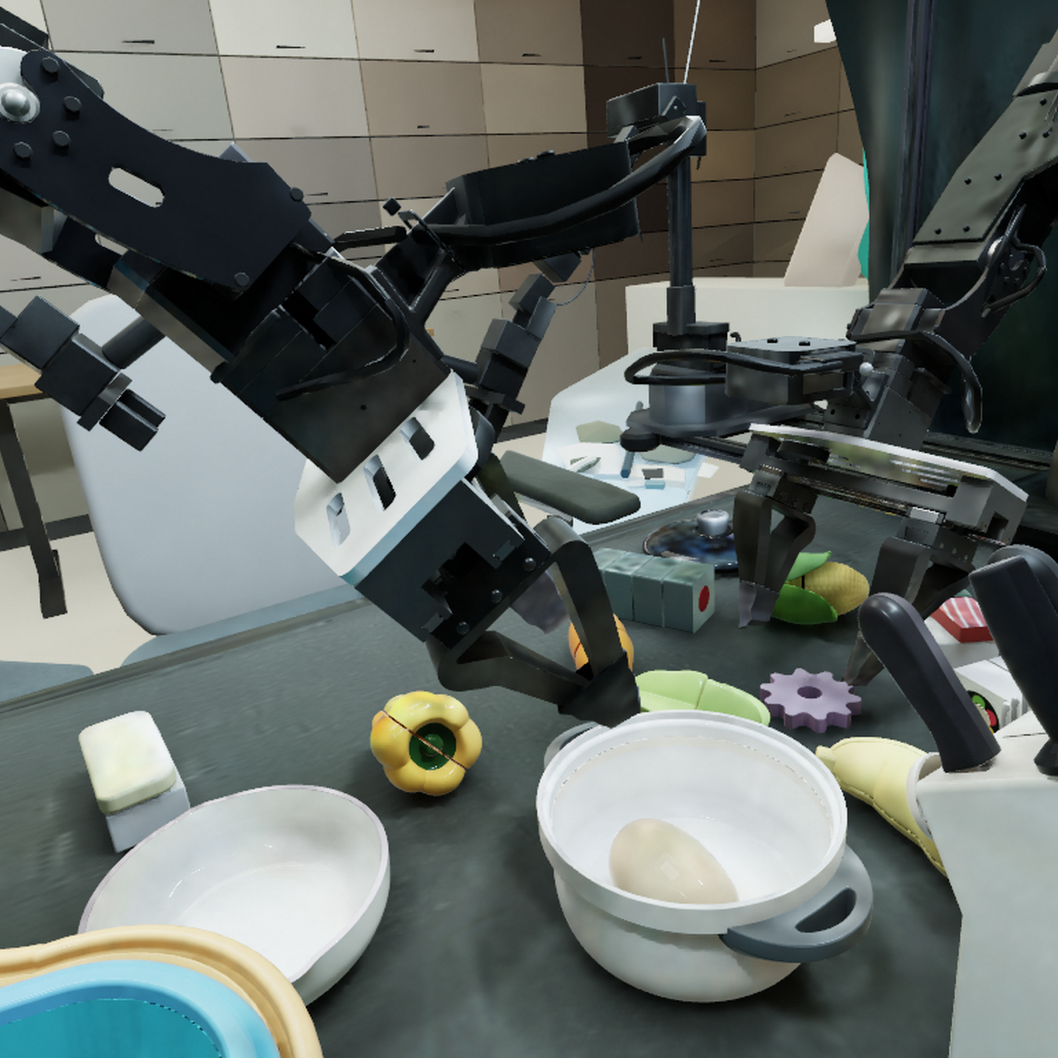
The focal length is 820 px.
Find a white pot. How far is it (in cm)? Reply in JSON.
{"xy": [806, 909], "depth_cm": 27.1}
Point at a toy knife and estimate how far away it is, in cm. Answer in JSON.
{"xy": [891, 634], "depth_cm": 24.0}
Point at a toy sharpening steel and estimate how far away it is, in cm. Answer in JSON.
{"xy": [1049, 696], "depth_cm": 20.3}
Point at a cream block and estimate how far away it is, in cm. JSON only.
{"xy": [113, 761], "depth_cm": 41.1}
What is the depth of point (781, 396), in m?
0.37
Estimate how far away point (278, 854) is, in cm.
37.8
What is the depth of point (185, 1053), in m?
0.16
